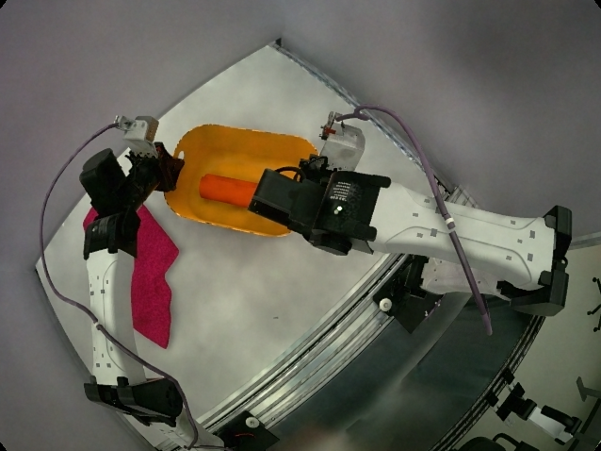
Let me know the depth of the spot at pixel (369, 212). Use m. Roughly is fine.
~0.23 meters
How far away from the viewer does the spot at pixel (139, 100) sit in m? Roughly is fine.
~0.53 meters
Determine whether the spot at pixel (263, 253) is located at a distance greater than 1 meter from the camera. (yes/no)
no
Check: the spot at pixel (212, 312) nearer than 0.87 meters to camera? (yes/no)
yes
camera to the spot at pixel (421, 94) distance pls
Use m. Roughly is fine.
~0.53 meters
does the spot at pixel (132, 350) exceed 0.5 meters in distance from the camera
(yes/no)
no
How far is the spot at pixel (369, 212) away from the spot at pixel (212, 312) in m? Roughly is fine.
~0.47 meters
